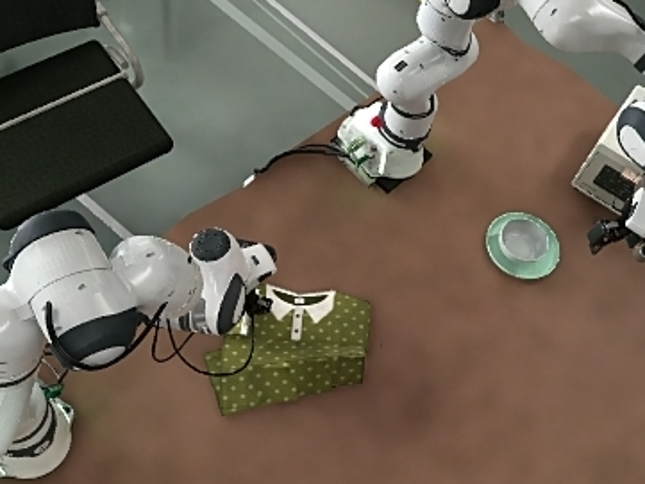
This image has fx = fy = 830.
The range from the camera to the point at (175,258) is 3.8 feet.
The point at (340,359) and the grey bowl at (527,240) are 2.0 feet apart.
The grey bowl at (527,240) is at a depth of 6.6 feet.
